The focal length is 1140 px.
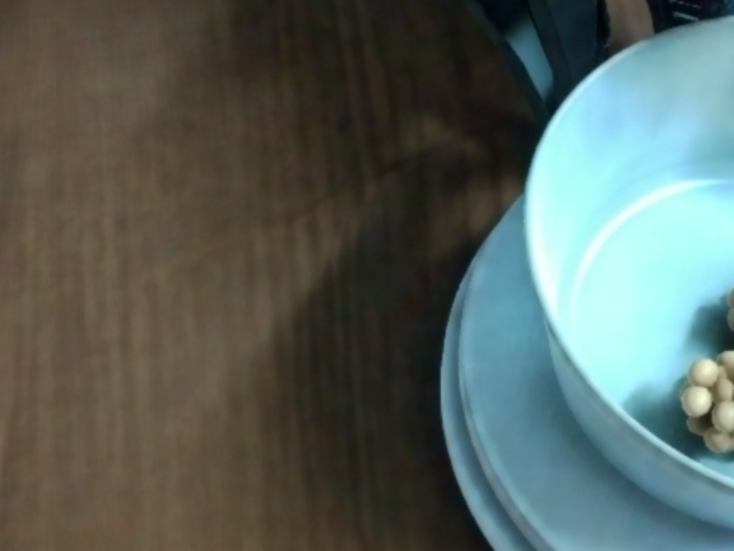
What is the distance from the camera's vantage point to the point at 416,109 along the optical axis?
356 millimetres

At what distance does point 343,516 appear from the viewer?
0.290 m

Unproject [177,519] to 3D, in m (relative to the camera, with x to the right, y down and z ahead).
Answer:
(-0.048, 0.062, 0.291)

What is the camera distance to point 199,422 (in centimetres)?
30.4

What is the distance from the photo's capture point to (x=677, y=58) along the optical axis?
0.855ft

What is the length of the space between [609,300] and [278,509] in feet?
0.326

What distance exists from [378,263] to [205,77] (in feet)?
0.285

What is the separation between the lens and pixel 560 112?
0.244 metres

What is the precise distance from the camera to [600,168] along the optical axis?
26.9 cm

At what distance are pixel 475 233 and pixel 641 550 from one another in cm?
11.8

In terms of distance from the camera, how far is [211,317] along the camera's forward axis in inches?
12.61

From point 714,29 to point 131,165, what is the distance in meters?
0.176

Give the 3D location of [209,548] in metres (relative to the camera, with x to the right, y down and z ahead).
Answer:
(-0.040, 0.069, 0.287)

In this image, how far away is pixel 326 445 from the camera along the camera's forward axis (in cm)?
30.0

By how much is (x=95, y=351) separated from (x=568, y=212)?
0.447 ft

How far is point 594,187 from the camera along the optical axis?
27.1 cm

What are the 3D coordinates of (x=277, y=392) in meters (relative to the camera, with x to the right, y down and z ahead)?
(-0.024, 0.032, 0.308)

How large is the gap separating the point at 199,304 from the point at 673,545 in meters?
0.148
